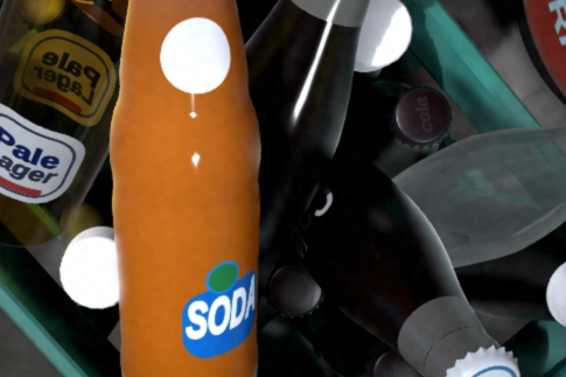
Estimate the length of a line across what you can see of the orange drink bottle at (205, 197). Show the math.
Physical size ≈ 5.1 cm
Opposite edges: (112, 197), (260, 197)
Size in the image = 260 − 112 = 148 px
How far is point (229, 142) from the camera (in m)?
0.240
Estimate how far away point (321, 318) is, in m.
0.433
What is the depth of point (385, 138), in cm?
37.1
